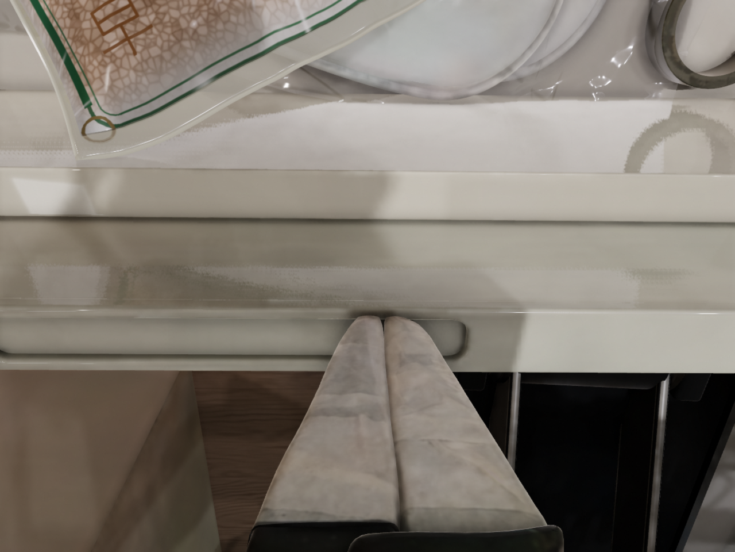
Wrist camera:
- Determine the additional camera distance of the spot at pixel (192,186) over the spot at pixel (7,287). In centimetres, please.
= 3.6
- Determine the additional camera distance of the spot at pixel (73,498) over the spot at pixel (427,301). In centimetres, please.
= 44.2
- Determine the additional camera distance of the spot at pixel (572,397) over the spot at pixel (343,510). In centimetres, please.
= 55.0
